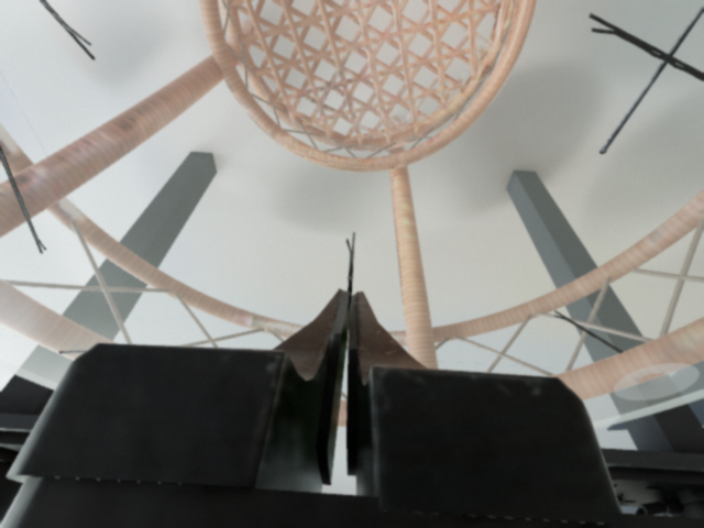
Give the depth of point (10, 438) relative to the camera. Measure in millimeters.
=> 297 mm.
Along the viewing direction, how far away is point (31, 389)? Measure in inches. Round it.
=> 13 in.
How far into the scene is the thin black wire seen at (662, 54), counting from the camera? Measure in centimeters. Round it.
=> 10 cm.
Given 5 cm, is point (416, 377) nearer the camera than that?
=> Yep.
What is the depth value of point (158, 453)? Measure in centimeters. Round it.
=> 3 cm.
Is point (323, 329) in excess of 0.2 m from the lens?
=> Nope.
